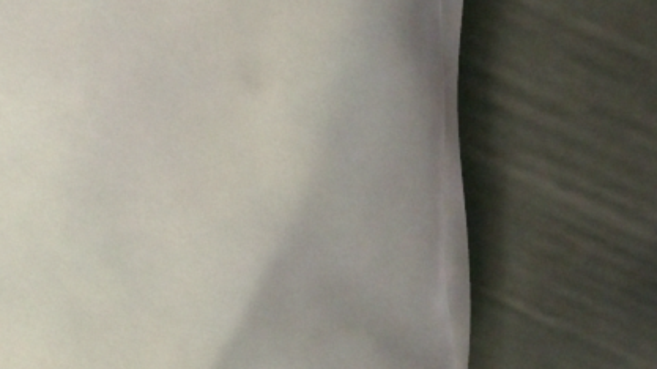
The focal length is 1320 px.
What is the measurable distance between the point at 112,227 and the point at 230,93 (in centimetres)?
2.3

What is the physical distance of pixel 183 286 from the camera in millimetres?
155

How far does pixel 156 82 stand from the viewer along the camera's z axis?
143 millimetres

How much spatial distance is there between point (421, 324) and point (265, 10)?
41 millimetres

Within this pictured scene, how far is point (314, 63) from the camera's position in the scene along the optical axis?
139mm

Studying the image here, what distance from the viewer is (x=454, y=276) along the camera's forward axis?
15.0 centimetres

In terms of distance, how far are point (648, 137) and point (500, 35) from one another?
20 mm

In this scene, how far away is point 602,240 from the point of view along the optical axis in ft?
0.50

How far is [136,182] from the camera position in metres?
0.15

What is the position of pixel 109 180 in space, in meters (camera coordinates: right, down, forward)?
(-0.025, 0.000, 0.150)

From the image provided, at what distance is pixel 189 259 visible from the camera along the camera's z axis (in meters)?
0.15

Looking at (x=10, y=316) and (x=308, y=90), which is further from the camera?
(x=10, y=316)

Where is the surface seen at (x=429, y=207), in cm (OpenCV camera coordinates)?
(1.1, 0.3, 14.5)

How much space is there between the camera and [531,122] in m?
0.15

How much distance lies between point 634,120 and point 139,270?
5.9 centimetres

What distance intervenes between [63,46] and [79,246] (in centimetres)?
2.5

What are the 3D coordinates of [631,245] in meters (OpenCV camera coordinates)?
(0.035, 0.007, 0.151)

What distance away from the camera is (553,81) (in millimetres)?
143
